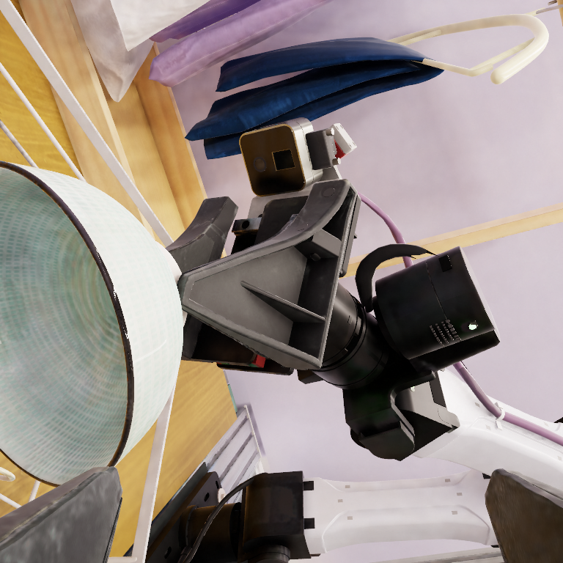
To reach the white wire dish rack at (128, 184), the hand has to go left.
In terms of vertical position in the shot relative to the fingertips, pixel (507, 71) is further up.
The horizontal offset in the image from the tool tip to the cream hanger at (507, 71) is 16.7 cm right.
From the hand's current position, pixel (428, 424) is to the right.
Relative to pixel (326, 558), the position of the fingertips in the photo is higher.
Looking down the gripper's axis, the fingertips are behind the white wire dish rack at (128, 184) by 36.0 cm.
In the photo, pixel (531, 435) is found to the right of the gripper.
